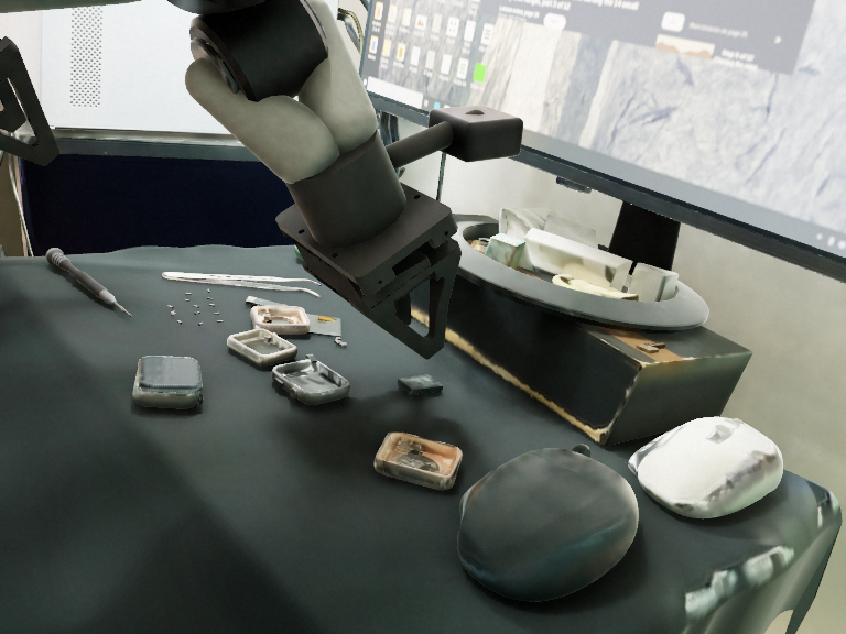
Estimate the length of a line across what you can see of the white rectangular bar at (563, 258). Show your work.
Real span ≈ 7.8 cm
Edges: (524, 246), (625, 278)
Span in the image = √((625 - 524)² + (278 - 246)²) = 106 px
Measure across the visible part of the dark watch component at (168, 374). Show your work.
Real span ≈ 3.5 cm
Edges: (137, 374), (201, 374)
Span in the image = 201 - 137 = 64 px
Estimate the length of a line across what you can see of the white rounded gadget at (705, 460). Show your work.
Real span ≈ 6.0 cm
Edges: (686, 422), (731, 512)
Span in the image = √((731 - 686)² + (512 - 422)²) = 101 px
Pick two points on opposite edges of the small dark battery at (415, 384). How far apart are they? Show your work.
Real span ≈ 2.7 cm
Edges: (400, 387), (439, 382)
Span in the image = √((439 - 400)² + (387 - 382)²) = 39 px
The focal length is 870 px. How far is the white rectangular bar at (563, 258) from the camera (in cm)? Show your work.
Distance from the camera = focal length × real span / span in the image = 870 × 7.8 / 106 = 64.0 cm
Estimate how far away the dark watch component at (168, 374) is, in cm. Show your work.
Distance from the camera = focal length × real span / span in the image = 870 × 3.5 / 64 = 47.6 cm
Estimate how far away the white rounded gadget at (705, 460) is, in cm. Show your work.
Distance from the camera = focal length × real span / span in the image = 870 × 6.0 / 101 = 51.7 cm
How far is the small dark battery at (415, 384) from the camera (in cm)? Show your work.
Distance from the camera = focal length × real span / span in the image = 870 × 2.7 / 39 = 60.2 cm
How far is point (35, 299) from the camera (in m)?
0.591
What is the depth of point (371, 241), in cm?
46.4
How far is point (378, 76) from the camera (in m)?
0.779
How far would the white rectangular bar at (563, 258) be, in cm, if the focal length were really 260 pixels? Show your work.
Distance from the camera = focal length × real span / span in the image = 260 × 7.8 / 106 = 19.1 cm
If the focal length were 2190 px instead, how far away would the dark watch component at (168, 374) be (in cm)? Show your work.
Distance from the camera = focal length × real span / span in the image = 2190 × 3.5 / 64 = 119.8 cm
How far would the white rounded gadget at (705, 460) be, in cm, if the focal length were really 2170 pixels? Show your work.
Distance from the camera = focal length × real span / span in the image = 2170 × 6.0 / 101 = 128.9 cm
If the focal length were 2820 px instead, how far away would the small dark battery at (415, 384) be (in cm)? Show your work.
Distance from the camera = focal length × real span / span in the image = 2820 × 2.7 / 39 = 195.2 cm
